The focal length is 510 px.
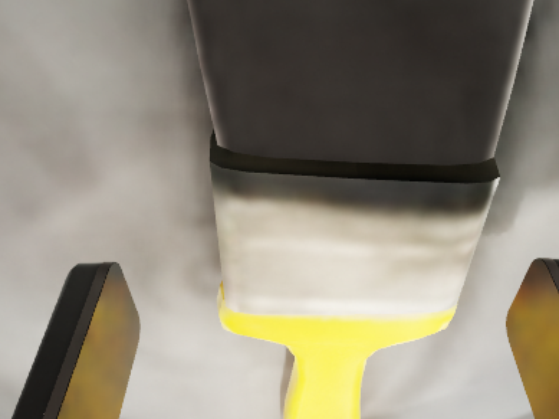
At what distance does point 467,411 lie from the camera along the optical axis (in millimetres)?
165

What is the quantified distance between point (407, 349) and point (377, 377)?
0.018 meters

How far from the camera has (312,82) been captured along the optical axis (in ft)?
0.206

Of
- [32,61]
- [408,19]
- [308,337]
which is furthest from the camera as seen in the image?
[308,337]

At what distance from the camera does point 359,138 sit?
0.227 ft

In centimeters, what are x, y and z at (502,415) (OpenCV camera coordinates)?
(7.3, 6.7, 16.7)

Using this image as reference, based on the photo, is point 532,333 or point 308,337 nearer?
point 532,333

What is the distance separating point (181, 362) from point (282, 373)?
0.029 metres

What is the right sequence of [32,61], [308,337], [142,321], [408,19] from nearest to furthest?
[408,19] < [32,61] < [308,337] < [142,321]

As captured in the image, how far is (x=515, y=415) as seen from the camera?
0.547ft

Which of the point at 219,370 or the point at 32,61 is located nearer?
the point at 32,61

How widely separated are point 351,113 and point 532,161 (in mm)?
44

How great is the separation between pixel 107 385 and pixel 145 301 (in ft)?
0.140

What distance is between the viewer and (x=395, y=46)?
59 millimetres

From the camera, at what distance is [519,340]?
0.090 meters

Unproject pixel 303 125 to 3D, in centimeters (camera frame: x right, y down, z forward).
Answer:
(0.3, -1.1, 6.8)

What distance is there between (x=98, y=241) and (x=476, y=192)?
0.076m

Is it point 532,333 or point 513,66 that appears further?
point 532,333

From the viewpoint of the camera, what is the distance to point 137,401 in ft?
0.537

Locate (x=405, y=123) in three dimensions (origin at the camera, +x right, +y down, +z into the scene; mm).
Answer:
(17, -12, 67)

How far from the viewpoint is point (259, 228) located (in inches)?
3.18

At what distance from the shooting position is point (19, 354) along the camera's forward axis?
144mm

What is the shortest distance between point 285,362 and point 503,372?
6.3 centimetres
